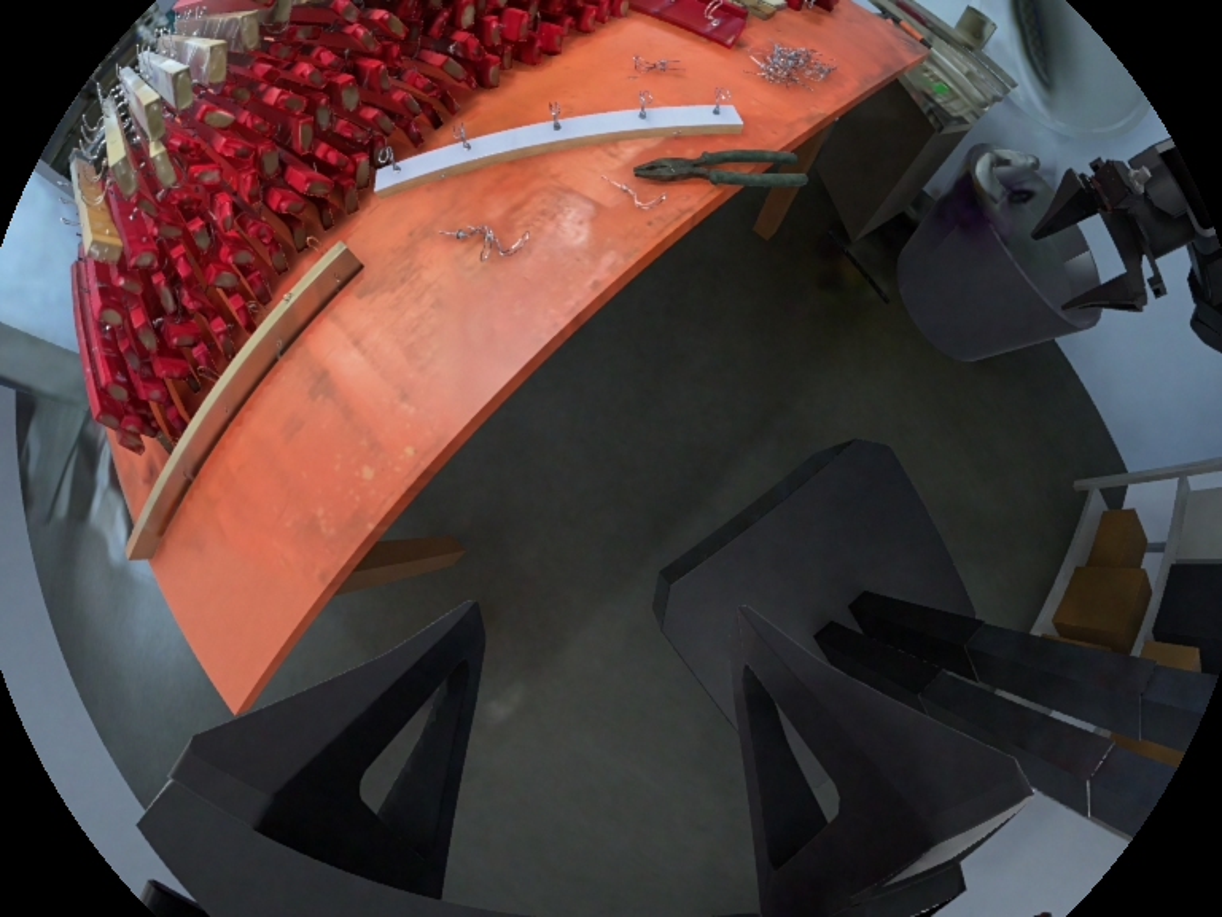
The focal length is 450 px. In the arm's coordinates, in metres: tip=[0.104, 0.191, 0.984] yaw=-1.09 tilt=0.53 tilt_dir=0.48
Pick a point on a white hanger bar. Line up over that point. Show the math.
White hanger bar: at (638, 123)
Going straight down, the gripper lands at: (615, 528)
Error right in the image ≈ 0.020 m
Error up in the image ≈ 0.399 m
Image right, in the arm's axes = (cos(yaw), sin(yaw)) = (cos(-1.09), sin(-1.09)) = (0.462, -0.887)
Image up, in the arm's axes = (-sin(yaw), cos(yaw)) = (0.887, 0.462)
Move = error right * image right + error up * image up = 0.020 * (0.462, -0.887) + 0.399 * (0.887, 0.462) = (0.363, 0.167) m
New position = tip + move = (0.104, 0.191) + (0.363, 0.167) = (0.467, 0.358) m
Length of the move = sqrt(0.363^2 + 0.167^2) = 0.400 m
Lined up already (within 0.02 m)? 0.400 >= 0.02, so no
